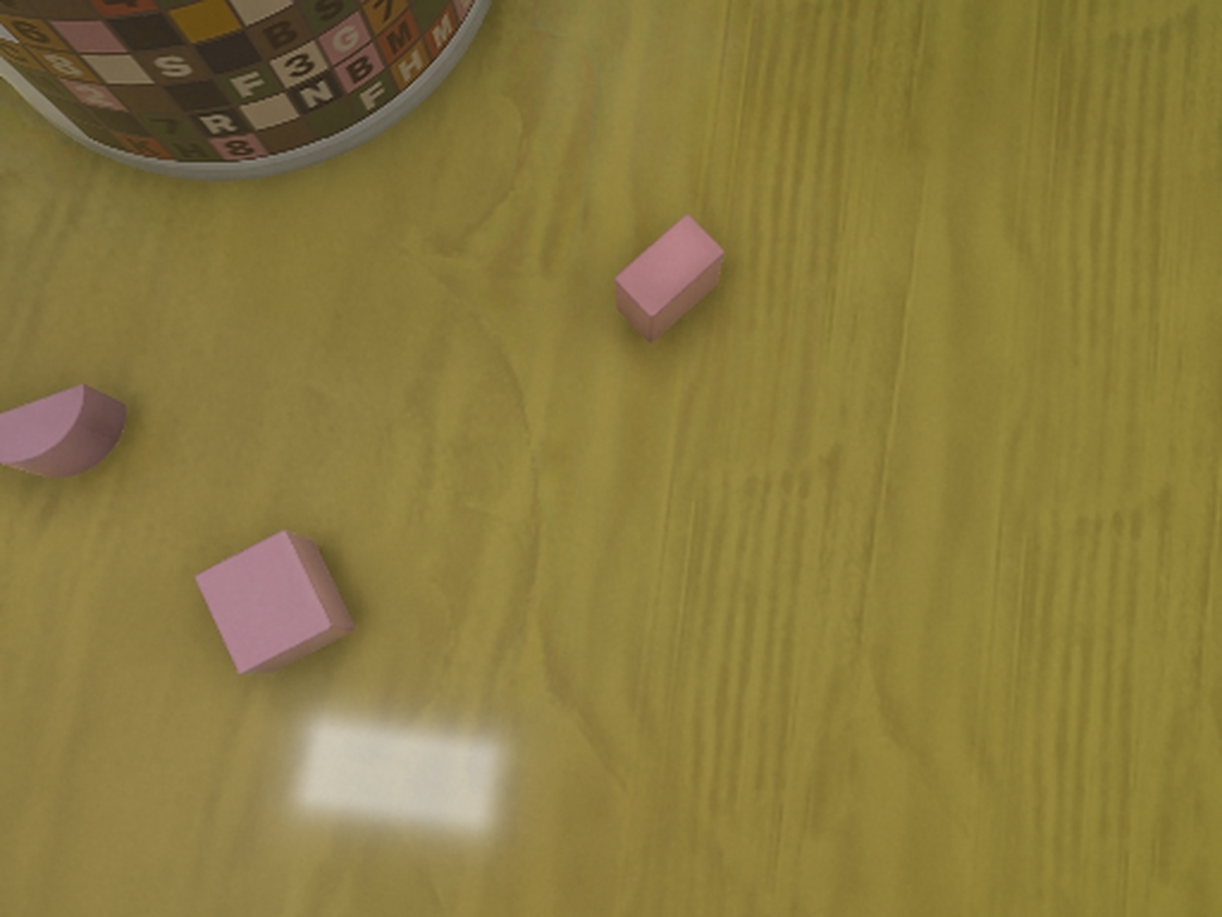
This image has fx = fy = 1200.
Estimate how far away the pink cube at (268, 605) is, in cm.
34.1
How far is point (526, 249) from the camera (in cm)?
36.1
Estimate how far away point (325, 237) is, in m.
0.363
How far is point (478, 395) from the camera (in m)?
0.354
